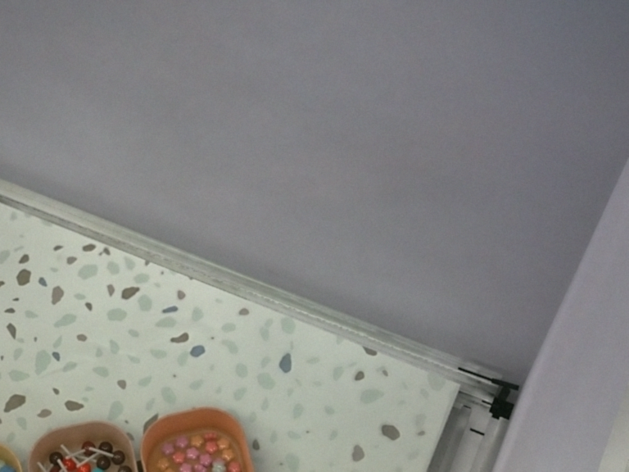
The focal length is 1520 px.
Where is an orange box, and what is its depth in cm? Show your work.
Pixel: (218, 419)
Endpoints: (141, 439), (246, 439)
Span in the image = 246 − 141 = 105 px
Actual span ≈ 9.9 cm
Distance = focal length × actual span / span in the image = 1520 × 9.9 / 105 = 143.3 cm
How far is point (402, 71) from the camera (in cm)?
117.9
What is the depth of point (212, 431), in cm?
147.8
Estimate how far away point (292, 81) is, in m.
1.253
